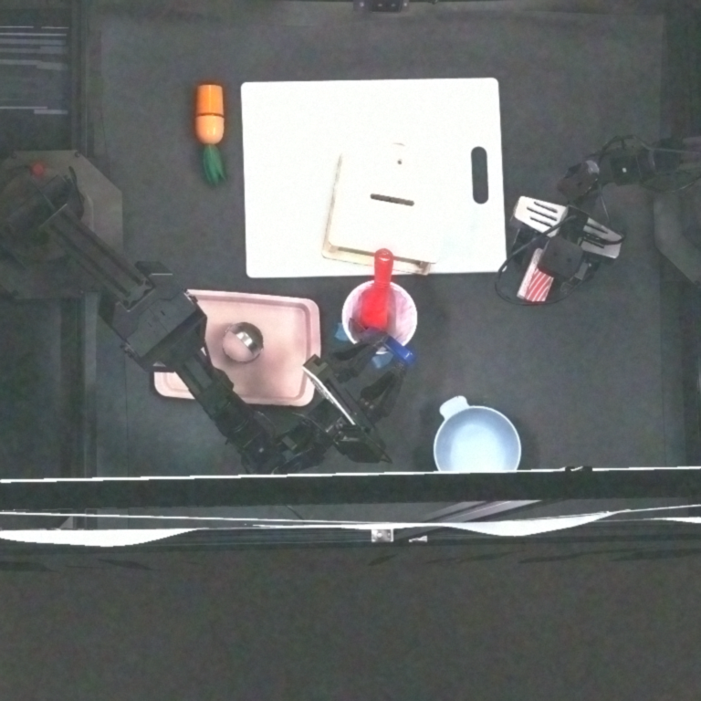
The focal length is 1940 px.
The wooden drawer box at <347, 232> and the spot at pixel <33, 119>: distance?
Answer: 0.48 m
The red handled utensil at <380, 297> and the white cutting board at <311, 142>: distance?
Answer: 0.26 m
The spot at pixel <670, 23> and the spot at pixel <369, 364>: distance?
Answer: 0.66 m
